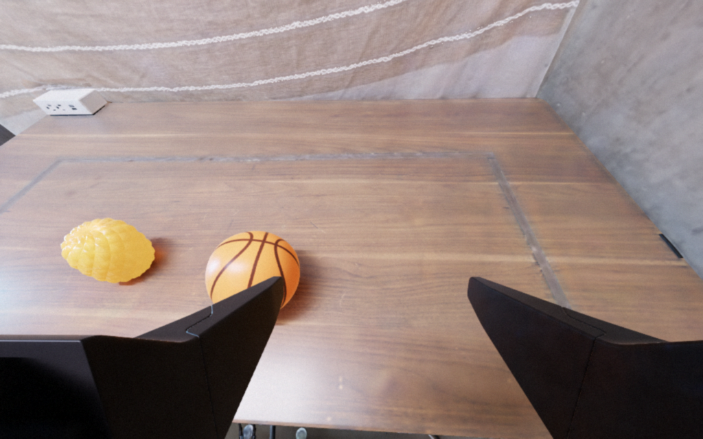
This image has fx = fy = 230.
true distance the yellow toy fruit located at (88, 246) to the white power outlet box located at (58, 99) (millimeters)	697
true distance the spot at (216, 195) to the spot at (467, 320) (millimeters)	512
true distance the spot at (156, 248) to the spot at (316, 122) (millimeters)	461
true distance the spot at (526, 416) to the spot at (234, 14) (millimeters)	895
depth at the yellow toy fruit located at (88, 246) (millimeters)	310
